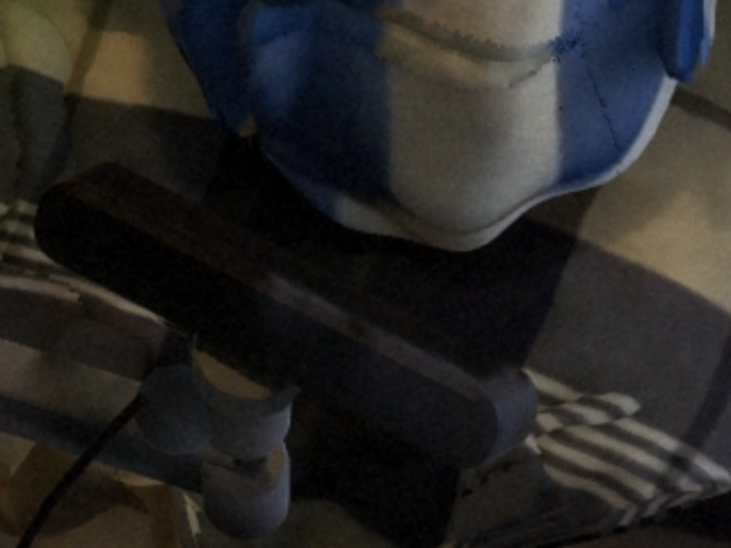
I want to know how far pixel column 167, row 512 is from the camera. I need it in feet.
10.9 ft.

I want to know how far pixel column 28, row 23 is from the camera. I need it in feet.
11.3 ft.

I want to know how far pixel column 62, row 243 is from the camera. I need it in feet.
8.8 ft.

